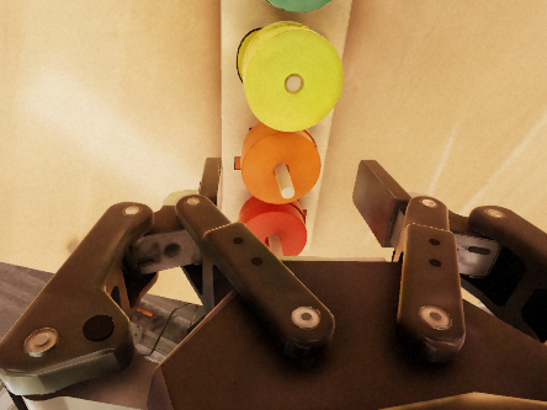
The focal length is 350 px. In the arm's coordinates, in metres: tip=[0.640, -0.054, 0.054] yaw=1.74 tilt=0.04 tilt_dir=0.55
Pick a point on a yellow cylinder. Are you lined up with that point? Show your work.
Yellow cylinder: at (271, 26)
Spot straight below the gripper: (284, 166)
Error right in the picture ≈ -0.011 m
Error up in the picture ≈ 0.061 m
Picture right, in the arm's axes = (cos(yaw), sin(yaw)) = (cos(1.74), sin(1.74)) = (-0.168, 0.986)
Picture up, in the arm's axes = (-sin(yaw), cos(yaw)) = (-0.986, -0.168)
Move = error right * picture right + error up * picture up = -0.011 * (-0.168, 0.986) + 0.061 * (-0.986, -0.168) = (-0.058, -0.021) m
Goal = tip + move = (0.640, -0.054) + (-0.058, -0.021) = (0.582, -0.075) m
Distance to move = sqrt((-0.058)^2 + (-0.021)^2) = 0.062 m
Lined up (within 0.02 m)? 0.062 >= 0.02, so no
